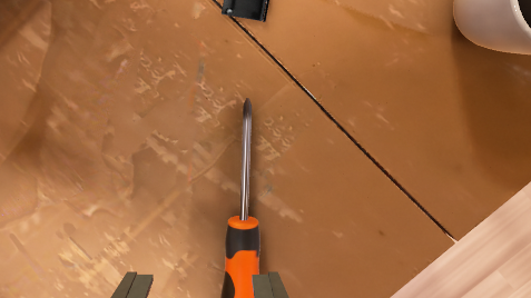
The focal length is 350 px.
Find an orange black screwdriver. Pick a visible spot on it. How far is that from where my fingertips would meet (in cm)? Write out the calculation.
Where the fingertips would meet: at (202, 293), depth ≈ 16.4 cm
Orange black screwdriver: at (239, 227), depth ≈ 21.3 cm
Ahead = object depth − fingertip depth = 21.3 − 16.4 = 4.9 cm
Right of the fingertips ≈ 2.0 cm
Down from the fingertips ≈ -1.7 cm
Distance = √(ahead² + right² + down²) = √(4.9² + 2.0² + (-1.7)²) = 5.6 cm
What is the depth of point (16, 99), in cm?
22.3
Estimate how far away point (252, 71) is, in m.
0.220
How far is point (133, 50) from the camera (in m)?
0.218
